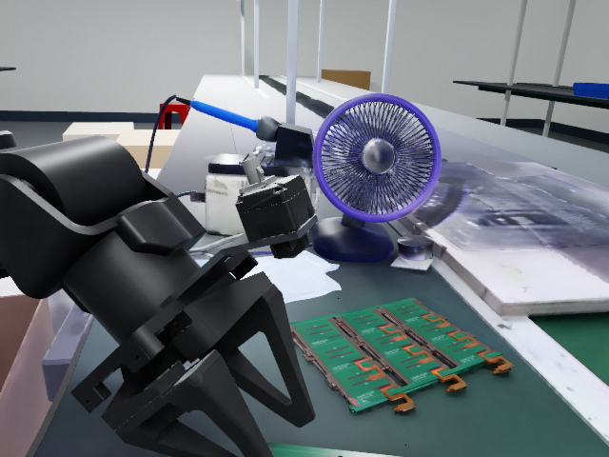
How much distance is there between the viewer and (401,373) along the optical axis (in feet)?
1.223

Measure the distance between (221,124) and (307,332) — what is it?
1.334 metres

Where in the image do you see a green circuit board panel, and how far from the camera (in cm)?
[324, 335], 41.7 cm

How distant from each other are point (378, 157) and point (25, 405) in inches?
34.15

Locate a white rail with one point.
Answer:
[591,396]

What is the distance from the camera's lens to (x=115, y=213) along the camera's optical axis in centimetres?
24.9

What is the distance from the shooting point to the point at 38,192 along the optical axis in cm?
22.0

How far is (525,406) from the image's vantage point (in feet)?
1.148

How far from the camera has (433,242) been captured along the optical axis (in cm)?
58.3

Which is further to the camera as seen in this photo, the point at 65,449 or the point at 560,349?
the point at 560,349

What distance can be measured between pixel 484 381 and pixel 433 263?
220 mm

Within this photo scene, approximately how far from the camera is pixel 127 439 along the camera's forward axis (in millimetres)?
226

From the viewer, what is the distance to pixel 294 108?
1.608 metres

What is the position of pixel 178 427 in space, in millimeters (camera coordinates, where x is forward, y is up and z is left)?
(237, -99, 63)

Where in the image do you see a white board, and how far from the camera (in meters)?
(567, 274), 0.520 meters

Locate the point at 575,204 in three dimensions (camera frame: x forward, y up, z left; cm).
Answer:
(74.5, 3.8, -42.4)

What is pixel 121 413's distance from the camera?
0.222 meters

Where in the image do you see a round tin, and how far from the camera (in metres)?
(409,245), 0.576 metres

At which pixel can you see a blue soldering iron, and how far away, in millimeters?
[254,123], 638 millimeters

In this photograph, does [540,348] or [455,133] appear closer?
[540,348]

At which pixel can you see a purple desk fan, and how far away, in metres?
[394,167], 0.532 metres

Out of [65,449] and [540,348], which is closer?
[65,449]

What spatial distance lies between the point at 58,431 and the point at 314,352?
190mm
